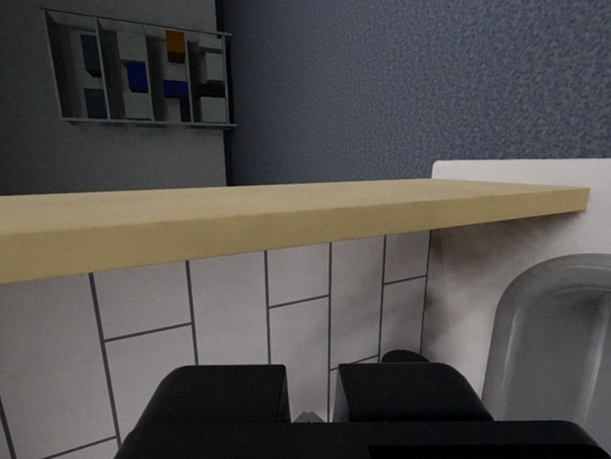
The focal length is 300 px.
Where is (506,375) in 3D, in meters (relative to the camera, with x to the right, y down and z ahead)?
(0.101, 0.073, 0.153)

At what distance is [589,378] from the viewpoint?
0.585ft

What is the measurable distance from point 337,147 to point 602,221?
4.799 ft

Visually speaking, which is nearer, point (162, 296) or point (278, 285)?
point (162, 296)

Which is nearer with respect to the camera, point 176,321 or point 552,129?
point 176,321

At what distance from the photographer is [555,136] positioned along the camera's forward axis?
0.67 metres

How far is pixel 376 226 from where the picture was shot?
8.0 cm

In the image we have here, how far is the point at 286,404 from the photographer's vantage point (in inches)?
1.95

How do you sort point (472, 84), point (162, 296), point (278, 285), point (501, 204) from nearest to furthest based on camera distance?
point (501, 204)
point (162, 296)
point (278, 285)
point (472, 84)

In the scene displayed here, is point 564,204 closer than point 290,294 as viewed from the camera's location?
Yes

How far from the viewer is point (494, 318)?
15.6cm

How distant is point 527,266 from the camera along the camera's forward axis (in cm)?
14.3

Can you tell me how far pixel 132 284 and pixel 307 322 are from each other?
0.300ft

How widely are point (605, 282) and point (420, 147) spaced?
99.7 centimetres

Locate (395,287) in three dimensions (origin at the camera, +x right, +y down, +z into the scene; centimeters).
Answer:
(5.7, 3.7, 19.1)

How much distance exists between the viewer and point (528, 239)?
5.57 inches

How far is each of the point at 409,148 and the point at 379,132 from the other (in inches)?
7.25

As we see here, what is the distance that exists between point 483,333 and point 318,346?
0.09 m

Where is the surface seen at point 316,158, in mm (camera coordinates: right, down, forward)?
(64, -415, 1736)

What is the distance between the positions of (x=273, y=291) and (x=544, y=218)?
13.0 centimetres

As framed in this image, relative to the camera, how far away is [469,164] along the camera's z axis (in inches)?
6.49

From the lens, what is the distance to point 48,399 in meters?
0.12

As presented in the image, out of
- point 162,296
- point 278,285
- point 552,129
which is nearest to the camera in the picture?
point 162,296
